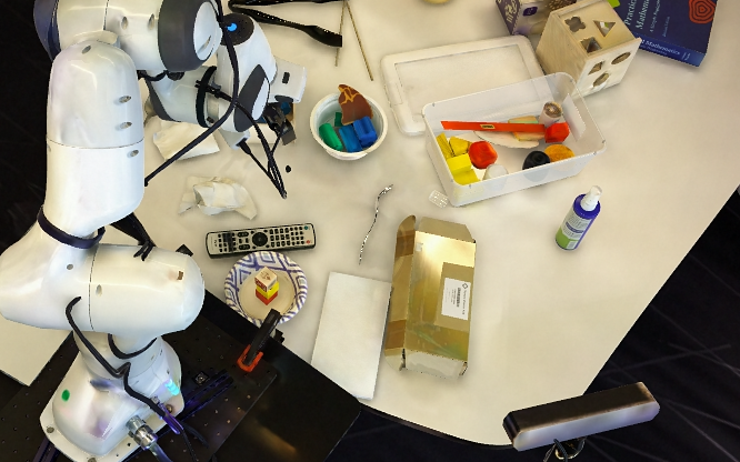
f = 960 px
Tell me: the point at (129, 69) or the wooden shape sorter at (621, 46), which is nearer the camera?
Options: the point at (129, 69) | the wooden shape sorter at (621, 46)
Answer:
the point at (129, 69)
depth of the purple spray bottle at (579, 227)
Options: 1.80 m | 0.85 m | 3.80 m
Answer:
1.80 m
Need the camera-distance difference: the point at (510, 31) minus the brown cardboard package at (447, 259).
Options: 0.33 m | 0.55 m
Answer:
0.33 m
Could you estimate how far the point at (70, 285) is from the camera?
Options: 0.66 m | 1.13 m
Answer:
1.13 m
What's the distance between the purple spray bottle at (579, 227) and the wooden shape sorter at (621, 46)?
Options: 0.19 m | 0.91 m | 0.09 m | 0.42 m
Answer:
0.42 m
